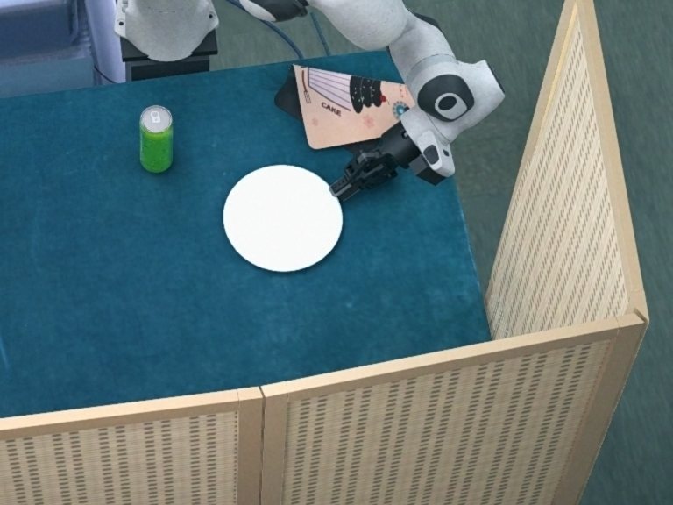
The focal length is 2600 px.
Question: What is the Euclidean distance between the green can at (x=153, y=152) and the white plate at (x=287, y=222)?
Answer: Around 26 centimetres.

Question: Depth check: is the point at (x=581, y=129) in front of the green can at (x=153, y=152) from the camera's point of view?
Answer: yes

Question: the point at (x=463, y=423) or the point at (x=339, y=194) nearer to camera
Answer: I'd say the point at (x=463, y=423).

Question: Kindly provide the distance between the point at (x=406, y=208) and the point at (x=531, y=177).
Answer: It's about 55 centimetres.

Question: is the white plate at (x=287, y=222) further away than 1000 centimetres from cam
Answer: no

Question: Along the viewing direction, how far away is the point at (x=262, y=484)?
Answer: Estimated at 356 centimetres.

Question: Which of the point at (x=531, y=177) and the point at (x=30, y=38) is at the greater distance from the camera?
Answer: The point at (x=30, y=38) is the more distant one.

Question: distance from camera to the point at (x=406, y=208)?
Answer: 454 centimetres, roughly.

